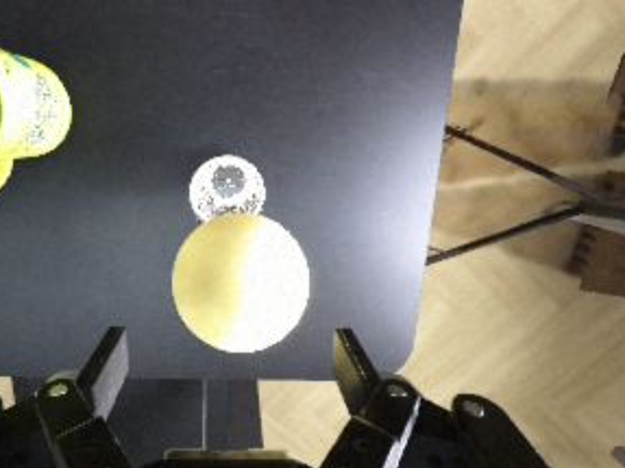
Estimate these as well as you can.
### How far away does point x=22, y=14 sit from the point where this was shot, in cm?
23.3

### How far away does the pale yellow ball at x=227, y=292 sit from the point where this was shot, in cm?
15.5

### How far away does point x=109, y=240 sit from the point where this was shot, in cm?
30.6

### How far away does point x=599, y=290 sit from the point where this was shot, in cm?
140.7

